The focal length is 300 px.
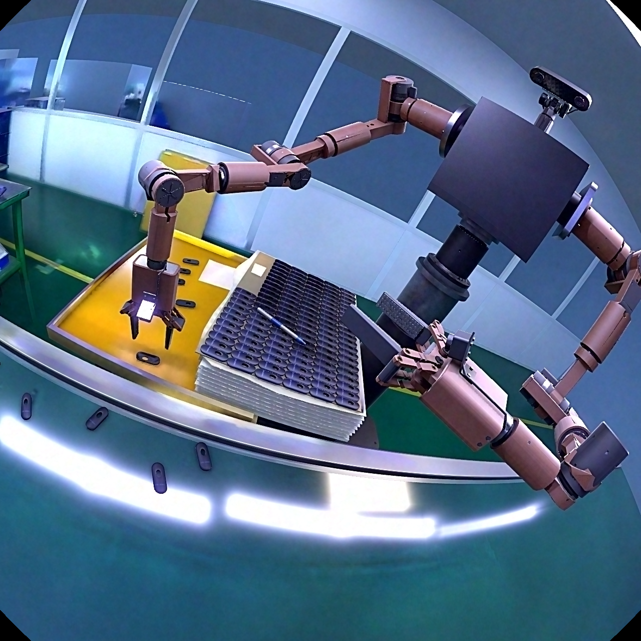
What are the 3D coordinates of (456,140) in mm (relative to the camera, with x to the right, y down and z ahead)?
(299, -394, 524)

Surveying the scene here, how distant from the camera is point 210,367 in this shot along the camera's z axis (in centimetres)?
52.6

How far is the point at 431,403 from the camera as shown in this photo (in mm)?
261

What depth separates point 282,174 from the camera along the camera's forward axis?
545 millimetres

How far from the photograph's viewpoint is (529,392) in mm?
464

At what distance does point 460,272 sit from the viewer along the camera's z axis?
64.8cm

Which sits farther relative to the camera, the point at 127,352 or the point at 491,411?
the point at 127,352

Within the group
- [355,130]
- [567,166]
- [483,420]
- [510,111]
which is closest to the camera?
[483,420]

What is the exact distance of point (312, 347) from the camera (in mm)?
679

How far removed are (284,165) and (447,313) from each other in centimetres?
52.4

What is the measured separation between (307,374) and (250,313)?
19.5cm

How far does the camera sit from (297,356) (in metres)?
0.633

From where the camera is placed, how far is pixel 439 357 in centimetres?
27.4

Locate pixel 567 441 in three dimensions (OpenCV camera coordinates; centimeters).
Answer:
(33.9, 16.6, 28.5)

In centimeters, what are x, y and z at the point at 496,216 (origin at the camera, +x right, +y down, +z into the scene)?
(37.0, -22.0, 52.4)

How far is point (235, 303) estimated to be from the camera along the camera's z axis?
2.200 ft

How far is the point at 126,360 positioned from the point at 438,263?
29.40 inches

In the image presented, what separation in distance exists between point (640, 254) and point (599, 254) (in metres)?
0.109

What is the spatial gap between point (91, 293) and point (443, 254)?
893 mm

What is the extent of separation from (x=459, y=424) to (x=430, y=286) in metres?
0.483

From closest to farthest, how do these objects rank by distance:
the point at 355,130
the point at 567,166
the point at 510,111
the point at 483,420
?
the point at 483,420 < the point at 567,166 < the point at 510,111 < the point at 355,130

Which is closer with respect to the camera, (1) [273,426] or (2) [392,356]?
(2) [392,356]

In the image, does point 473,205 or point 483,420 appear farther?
point 473,205
